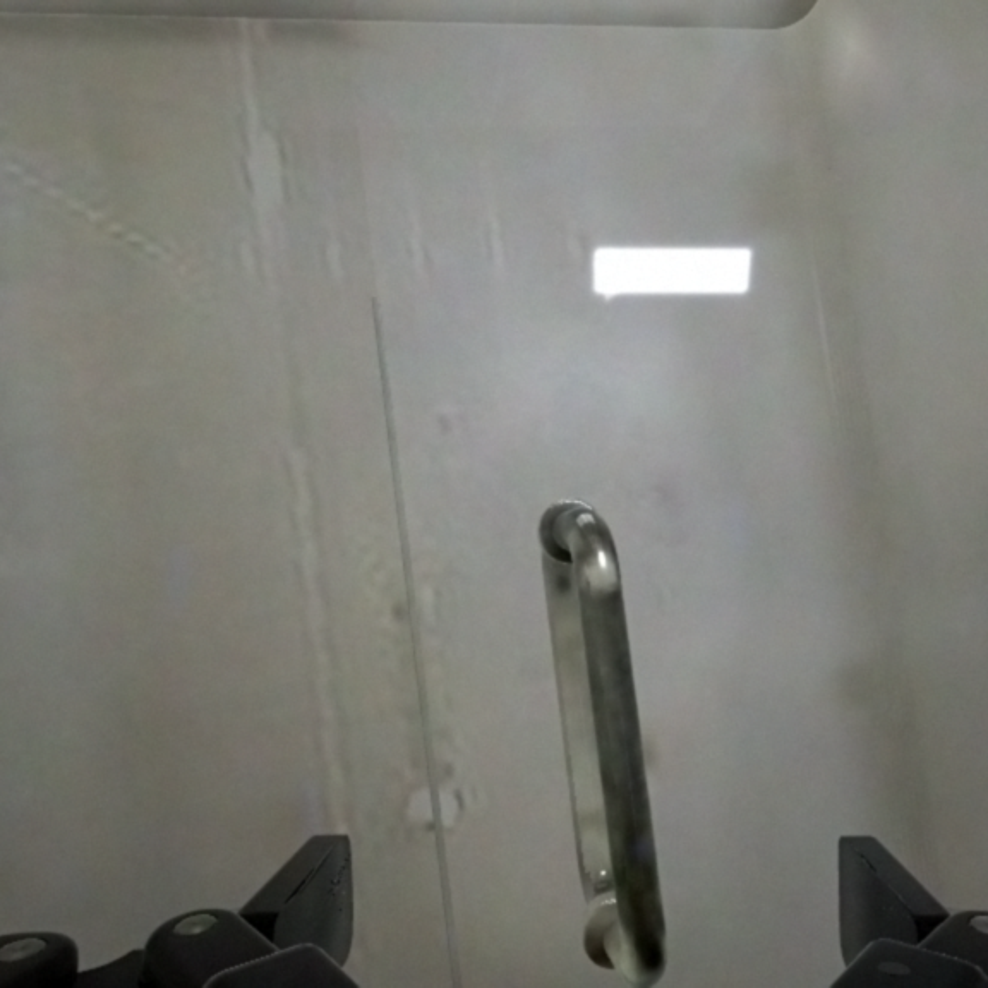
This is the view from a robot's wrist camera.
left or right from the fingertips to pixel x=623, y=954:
right
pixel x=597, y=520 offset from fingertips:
right 0.1 cm, up 7.8 cm, forward 21.7 cm
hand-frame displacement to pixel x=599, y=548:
right 0.2 cm, up 6.5 cm, forward 20.7 cm
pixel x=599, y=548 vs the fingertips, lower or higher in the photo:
higher
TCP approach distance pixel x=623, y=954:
21.7 cm
